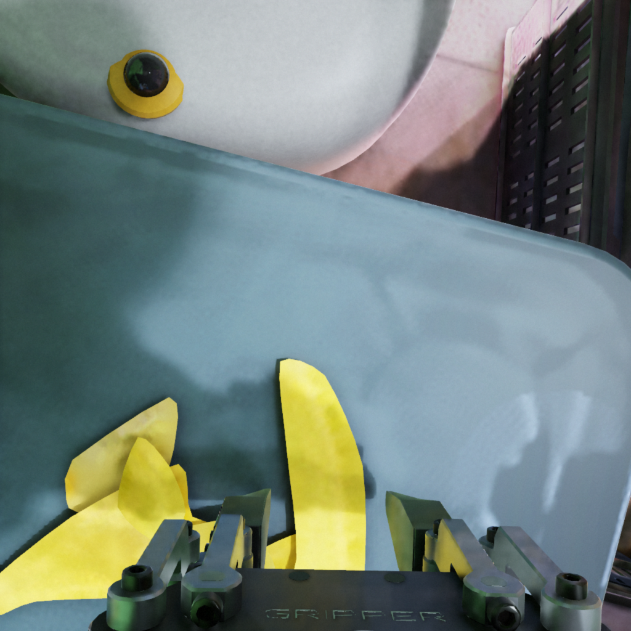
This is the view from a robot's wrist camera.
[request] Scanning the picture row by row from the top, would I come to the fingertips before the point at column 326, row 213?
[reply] No.
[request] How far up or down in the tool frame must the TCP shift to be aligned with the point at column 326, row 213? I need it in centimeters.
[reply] The gripper should go 10.3 cm up.
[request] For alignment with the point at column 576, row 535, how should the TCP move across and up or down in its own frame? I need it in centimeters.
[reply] Go 9.5 cm right and 1.8 cm down.
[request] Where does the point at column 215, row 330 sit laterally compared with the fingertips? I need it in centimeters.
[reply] About 4.1 cm left.
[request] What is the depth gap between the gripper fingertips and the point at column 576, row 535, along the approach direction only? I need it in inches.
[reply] 0.4 in more.
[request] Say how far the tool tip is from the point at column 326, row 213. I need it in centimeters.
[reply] About 10.4 cm.
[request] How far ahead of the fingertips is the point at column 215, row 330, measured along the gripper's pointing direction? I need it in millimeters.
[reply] 6 mm ahead.
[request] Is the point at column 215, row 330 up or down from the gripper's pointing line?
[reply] Move the gripper up.
